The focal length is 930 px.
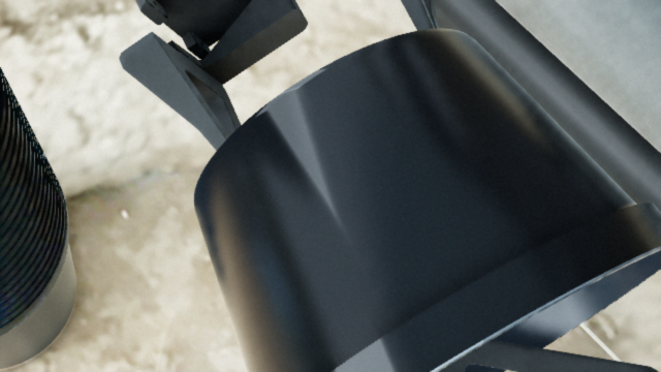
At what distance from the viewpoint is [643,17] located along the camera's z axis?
536 mm

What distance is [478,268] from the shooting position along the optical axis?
232 mm

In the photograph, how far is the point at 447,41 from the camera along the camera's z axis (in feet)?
0.916

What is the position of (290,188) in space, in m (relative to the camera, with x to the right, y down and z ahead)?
(-0.011, 0.001, 0.257)

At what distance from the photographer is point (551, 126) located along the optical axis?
0.900ft

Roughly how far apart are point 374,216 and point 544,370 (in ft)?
0.425

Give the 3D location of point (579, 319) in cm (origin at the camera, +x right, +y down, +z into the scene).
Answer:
(9.2, 5.0, 34.4)

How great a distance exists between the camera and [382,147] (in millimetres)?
251

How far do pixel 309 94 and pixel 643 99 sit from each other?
0.343 m

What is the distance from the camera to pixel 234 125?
1.370 feet

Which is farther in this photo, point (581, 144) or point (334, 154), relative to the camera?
point (581, 144)

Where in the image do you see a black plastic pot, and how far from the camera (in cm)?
(398, 217), 24.2 cm

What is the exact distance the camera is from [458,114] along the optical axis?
0.846 feet

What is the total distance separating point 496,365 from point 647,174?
0.973 feet

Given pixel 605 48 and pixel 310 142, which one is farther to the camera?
pixel 605 48

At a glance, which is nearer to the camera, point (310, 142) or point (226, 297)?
point (310, 142)

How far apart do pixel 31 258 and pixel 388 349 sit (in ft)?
1.152

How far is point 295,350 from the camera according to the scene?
0.819ft
